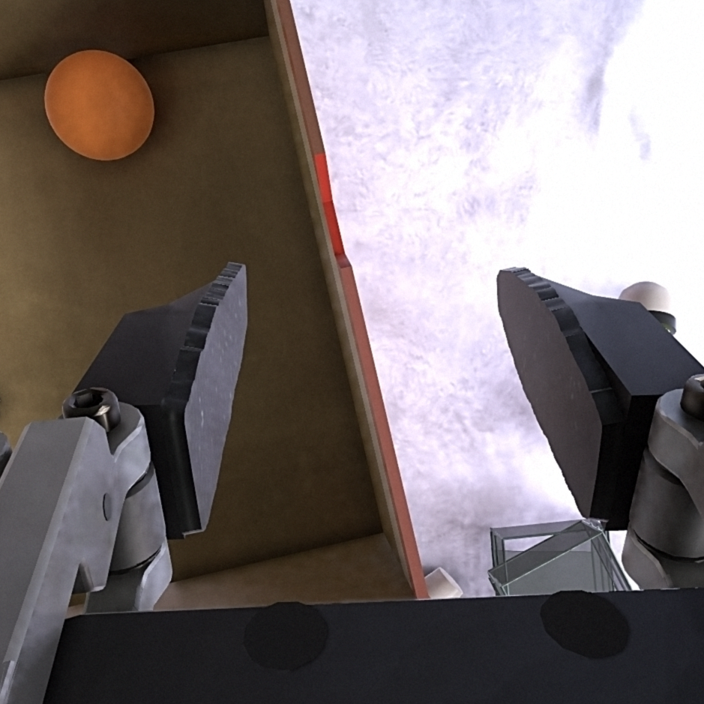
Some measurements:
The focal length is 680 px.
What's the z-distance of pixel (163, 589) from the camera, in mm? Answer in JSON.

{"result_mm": 79}

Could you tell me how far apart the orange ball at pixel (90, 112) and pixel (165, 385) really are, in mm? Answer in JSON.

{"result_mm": 204}

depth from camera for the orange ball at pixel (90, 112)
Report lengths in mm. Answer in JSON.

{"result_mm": 248}

